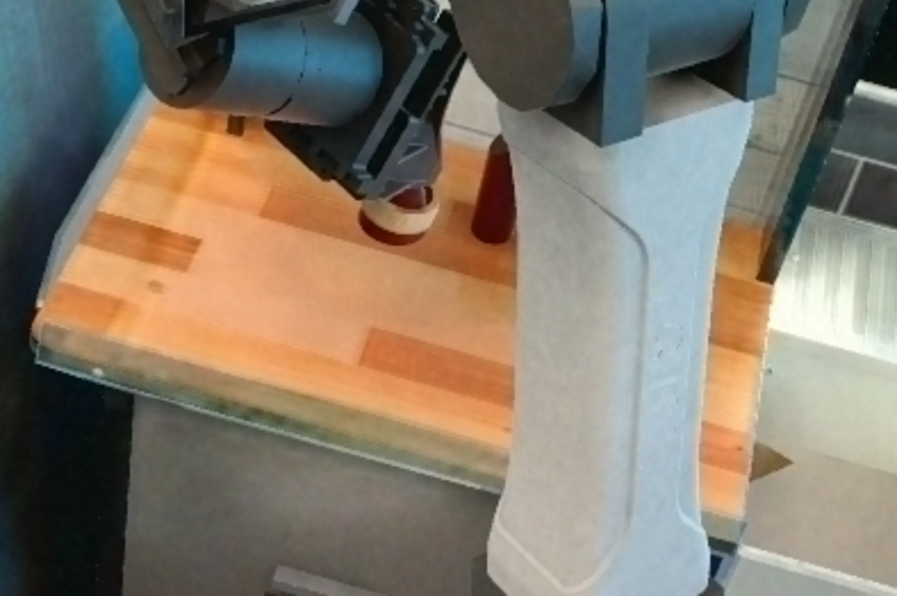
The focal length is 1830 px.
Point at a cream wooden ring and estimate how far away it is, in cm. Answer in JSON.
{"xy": [390, 221], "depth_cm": 96.4}
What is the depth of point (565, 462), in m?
0.598
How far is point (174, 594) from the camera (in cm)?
112.7
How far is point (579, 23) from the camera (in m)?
0.492
